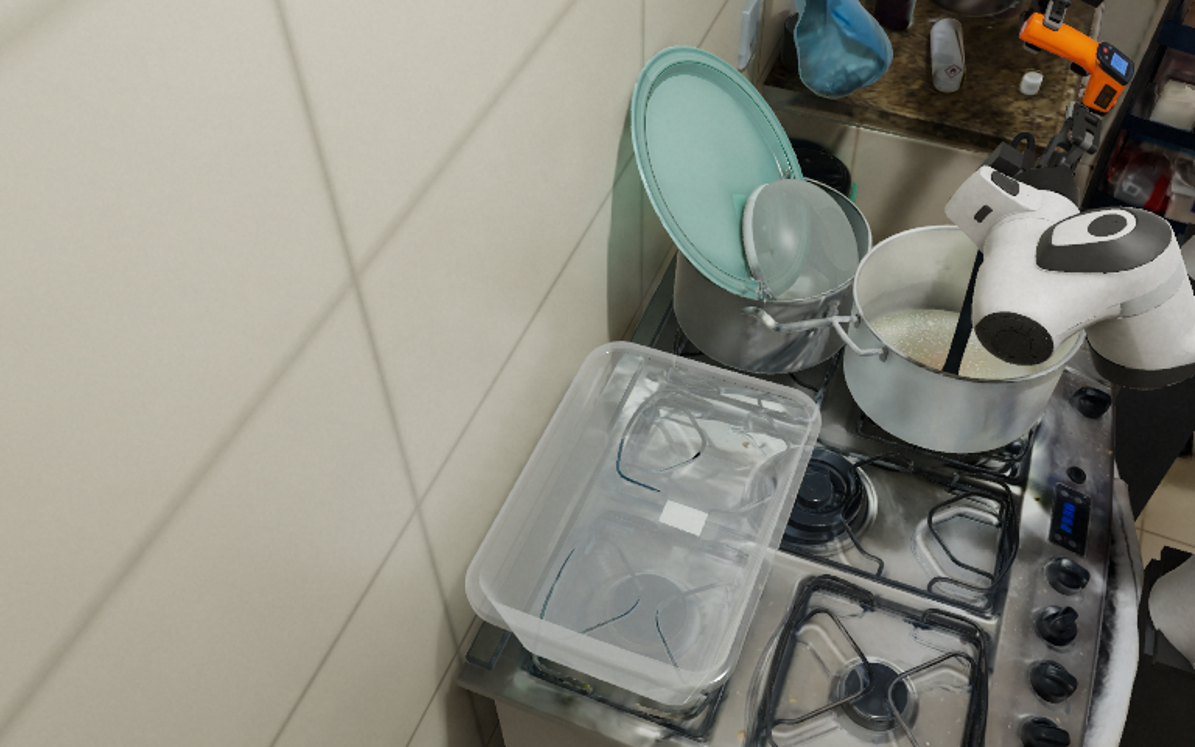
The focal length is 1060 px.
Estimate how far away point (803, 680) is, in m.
1.202
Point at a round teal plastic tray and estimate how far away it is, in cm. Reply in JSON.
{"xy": [691, 133], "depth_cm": 136.3}
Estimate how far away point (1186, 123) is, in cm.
269.4
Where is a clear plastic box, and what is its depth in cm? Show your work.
Location: (613, 539)
Endpoints: (582, 672), (694, 361)
Apparent size = √((694 − 582)² + (672 − 361)²) = 331 px
True size ≈ 38.7 cm
Distance from the camera = focal length × true size ÷ apparent size = 1060 × 38.7 ÷ 331 = 123.9 cm
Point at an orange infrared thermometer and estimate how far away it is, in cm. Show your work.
Location: (1108, 59)
Endpoints: (1028, 17), (1120, 93)
Apparent size = √((1120 − 1028)² + (93 − 17)²) = 119 px
True size ≈ 14.9 cm
Distance from the camera = focal length × true size ÷ apparent size = 1060 × 14.9 ÷ 119 = 132.7 cm
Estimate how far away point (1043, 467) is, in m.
1.378
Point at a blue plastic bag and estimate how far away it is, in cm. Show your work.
Location: (844, 31)
Endpoints: (796, 49), (892, 49)
Apparent size = 892 − 796 = 96 px
True size ≈ 15.5 cm
Distance from the camera = focal length × true size ÷ apparent size = 1060 × 15.5 ÷ 96 = 171.1 cm
